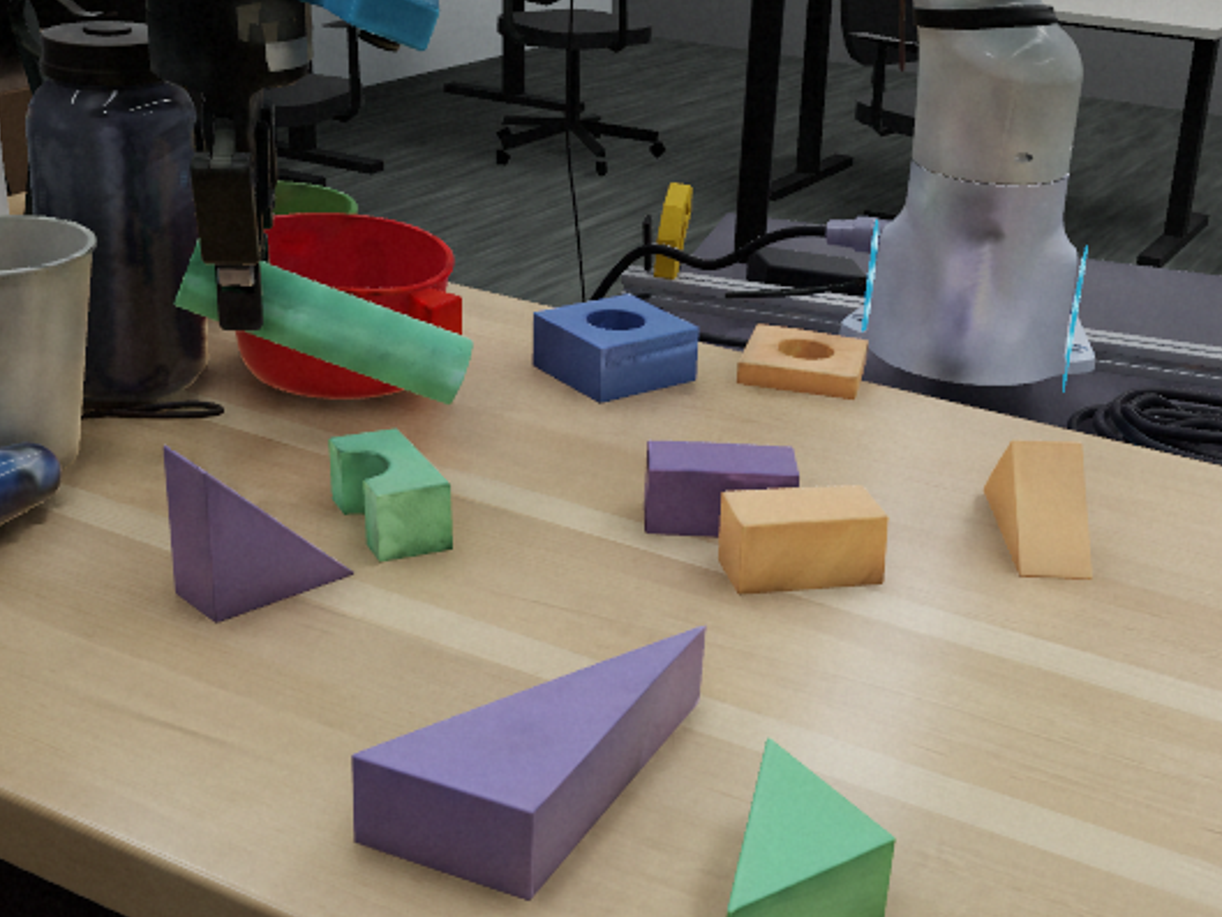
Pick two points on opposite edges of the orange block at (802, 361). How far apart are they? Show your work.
Actual span ≈ 7.7 cm
Opposite edges: (744, 353), (863, 370)
Span in pixels = √((863 - 744)² + (370 - 353)²) = 120 px
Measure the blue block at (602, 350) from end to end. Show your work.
Actual span ≈ 11.0 cm
Opposite edges: (531, 364), (699, 332)
Span in pixels = √((699 - 531)² + (364 - 332)²) = 171 px
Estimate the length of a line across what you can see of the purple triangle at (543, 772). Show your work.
Actual span ≈ 6.5 cm
Opposite edges: (514, 693), (572, 849)
Span in pixels = √((572 - 514)² + (849 - 693)²) = 166 px
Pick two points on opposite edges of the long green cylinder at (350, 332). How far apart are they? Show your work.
Actual span ≈ 11.0 cm
Opposite edges: (263, 300), (464, 374)
Span in pixels = √((464 - 263)² + (374 - 300)²) = 214 px
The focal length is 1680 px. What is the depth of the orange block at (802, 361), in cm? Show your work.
Depth = focal length × actual span / span in pixels = 1680 × 7.7 / 120 = 107.8 cm
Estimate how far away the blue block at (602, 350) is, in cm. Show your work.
Depth = focal length × actual span / span in pixels = 1680 × 11.0 / 171 = 108.1 cm
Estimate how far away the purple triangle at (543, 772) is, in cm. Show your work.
Depth = focal length × actual span / span in pixels = 1680 × 6.5 / 166 = 65.8 cm
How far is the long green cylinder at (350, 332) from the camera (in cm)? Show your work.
Depth = focal length × actual span / span in pixels = 1680 × 11.0 / 214 = 86.4 cm
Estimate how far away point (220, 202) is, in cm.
79.3
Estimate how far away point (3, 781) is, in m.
0.646
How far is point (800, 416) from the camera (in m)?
1.026
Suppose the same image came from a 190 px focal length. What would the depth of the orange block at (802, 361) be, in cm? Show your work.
Depth = focal length × actual span / span in pixels = 190 × 7.7 / 120 = 12.2 cm
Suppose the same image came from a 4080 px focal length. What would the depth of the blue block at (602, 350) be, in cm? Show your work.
Depth = focal length × actual span / span in pixels = 4080 × 11.0 / 171 = 262.5 cm
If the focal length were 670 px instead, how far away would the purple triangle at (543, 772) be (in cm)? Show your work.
Depth = focal length × actual span / span in pixels = 670 × 6.5 / 166 = 26.2 cm
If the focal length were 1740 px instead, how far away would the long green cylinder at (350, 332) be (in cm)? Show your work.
Depth = focal length × actual span / span in pixels = 1740 × 11.0 / 214 = 89.4 cm
